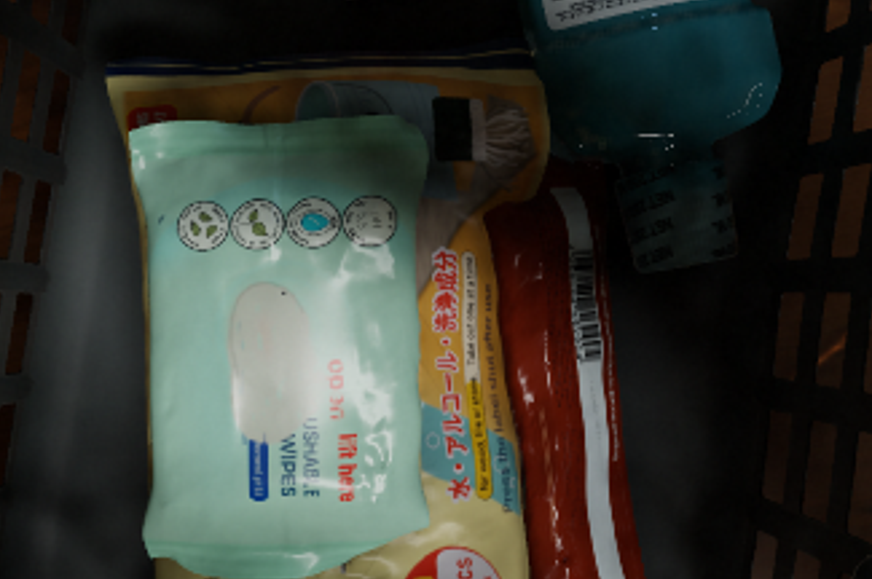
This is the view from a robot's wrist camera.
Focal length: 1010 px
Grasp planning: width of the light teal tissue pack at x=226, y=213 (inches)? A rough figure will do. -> The width across the light teal tissue pack at x=226, y=213 works out to 3 inches.
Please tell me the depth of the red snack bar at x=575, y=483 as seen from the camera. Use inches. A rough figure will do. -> In this image, the depth of the red snack bar at x=575, y=483 is roughly 12 inches.
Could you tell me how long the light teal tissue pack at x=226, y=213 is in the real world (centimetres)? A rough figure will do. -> The maximum extent of the light teal tissue pack at x=226, y=213 is roughly 13 centimetres.
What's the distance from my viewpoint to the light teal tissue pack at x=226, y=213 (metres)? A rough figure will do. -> The light teal tissue pack at x=226, y=213 sits 0.28 metres from the camera.
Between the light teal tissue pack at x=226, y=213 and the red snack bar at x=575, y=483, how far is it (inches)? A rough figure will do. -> The 3D distance between the red snack bar at x=575, y=483 and the light teal tissue pack at x=226, y=213 comes to 5 inches.
